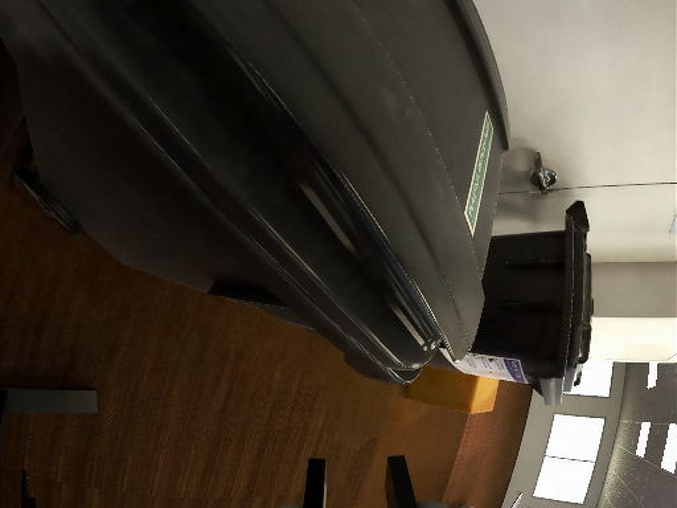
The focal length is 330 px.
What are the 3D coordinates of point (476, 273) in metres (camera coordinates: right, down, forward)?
(0.118, 0.016, 0.265)

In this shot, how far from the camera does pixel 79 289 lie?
710mm

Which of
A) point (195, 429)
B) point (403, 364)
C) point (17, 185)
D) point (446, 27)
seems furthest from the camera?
point (195, 429)

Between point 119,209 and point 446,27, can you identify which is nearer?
point 446,27

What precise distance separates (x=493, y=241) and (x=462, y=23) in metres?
0.716

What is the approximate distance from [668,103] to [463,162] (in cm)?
72.1

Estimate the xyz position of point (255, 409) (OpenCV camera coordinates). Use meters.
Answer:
(-0.316, 0.594, 1.144)

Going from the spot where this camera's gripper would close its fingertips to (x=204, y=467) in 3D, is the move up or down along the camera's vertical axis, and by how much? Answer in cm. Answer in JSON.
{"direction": "down", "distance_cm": 67.2}

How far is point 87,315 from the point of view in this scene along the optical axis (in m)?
0.723

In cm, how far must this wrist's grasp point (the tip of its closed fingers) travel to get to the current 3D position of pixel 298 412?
133.1

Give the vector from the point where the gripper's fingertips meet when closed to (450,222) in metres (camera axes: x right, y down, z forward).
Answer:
(0.065, -0.115, 0.084)

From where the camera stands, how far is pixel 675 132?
483 millimetres

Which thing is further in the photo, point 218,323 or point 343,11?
point 218,323

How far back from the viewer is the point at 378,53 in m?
0.147

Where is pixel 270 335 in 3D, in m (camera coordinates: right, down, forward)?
(-0.259, 0.309, 1.215)

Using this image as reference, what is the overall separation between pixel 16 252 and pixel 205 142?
0.897 metres

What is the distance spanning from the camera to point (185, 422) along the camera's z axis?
92.5cm

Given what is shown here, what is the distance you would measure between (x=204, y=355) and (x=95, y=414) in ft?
1.376

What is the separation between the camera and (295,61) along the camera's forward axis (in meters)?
0.108

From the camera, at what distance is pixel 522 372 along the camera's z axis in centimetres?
78.4

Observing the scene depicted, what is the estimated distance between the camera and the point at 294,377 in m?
1.296

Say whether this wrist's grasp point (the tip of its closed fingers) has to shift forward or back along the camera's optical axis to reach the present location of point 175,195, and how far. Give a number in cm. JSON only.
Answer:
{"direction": "forward", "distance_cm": 3.1}

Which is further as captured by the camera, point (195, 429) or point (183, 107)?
point (195, 429)

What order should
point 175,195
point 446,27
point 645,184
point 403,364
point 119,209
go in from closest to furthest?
1. point 175,195
2. point 403,364
3. point 446,27
4. point 119,209
5. point 645,184

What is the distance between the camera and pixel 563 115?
634 mm

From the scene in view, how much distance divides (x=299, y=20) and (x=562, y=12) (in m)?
0.651

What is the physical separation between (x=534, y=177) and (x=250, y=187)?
3.204 feet
